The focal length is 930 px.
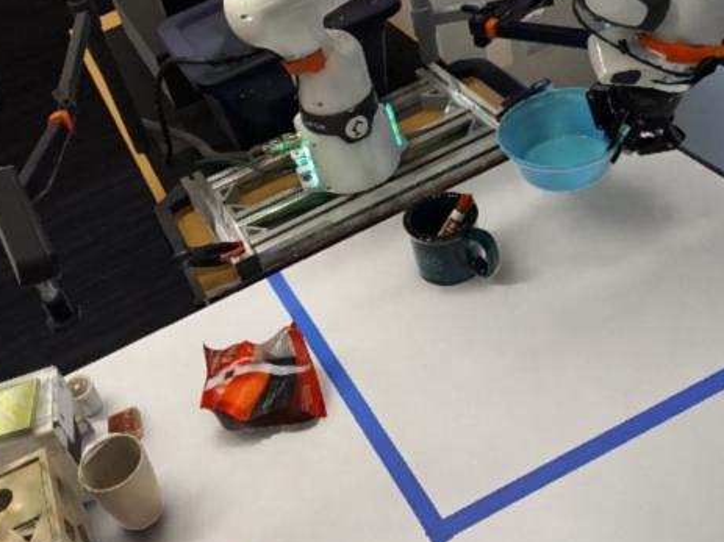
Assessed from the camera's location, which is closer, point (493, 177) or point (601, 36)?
point (601, 36)

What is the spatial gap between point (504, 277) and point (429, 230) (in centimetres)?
12.7

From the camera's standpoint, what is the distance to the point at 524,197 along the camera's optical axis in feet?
4.73

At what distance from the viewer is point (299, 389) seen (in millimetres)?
1205

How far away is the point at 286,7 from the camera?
4.006 feet

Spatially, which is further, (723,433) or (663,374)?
(663,374)

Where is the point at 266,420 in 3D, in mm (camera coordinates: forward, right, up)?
(1199, -122, -190)

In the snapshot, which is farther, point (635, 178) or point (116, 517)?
point (635, 178)

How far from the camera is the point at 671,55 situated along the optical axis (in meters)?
1.05

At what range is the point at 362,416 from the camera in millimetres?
1200

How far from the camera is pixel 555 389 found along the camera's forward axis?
3.845ft

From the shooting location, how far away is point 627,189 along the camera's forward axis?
1406 millimetres

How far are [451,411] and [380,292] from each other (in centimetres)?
23.9

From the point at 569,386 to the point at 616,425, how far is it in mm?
75

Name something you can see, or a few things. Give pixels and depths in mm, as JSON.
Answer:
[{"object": "dark cup", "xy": [460, 250], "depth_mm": 1293}, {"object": "beige cup", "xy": [102, 470], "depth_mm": 1133}, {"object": "red snack bag", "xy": [265, 370], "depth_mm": 1190}]

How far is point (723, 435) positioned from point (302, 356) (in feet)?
1.61

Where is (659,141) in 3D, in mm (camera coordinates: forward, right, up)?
(1195, 365, 162)

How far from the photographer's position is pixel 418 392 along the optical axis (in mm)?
1210
